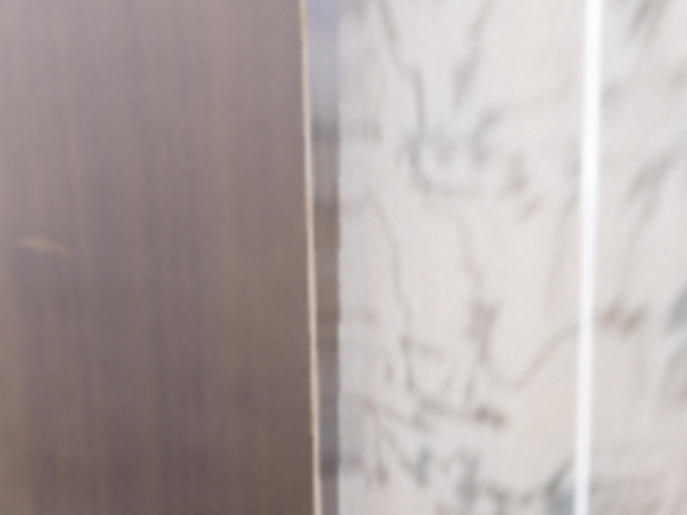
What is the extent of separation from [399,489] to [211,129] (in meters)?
0.155

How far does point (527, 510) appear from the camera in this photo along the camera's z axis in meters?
0.154

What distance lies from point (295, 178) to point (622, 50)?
17.2 centimetres

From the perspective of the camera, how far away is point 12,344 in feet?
1.019

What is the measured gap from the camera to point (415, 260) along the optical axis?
0.511 feet

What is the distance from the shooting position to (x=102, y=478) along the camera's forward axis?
31.9 centimetres

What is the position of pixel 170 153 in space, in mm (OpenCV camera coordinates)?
(-32, -20, 307)

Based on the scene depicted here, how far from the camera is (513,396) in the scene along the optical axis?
0.498ft

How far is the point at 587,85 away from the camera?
0.144m

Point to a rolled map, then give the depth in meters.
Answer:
(568, 328), 0.149 meters

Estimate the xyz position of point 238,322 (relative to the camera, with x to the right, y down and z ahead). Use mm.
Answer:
(-20, 13, 316)

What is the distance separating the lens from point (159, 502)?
0.321 metres

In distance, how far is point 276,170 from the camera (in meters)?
0.310
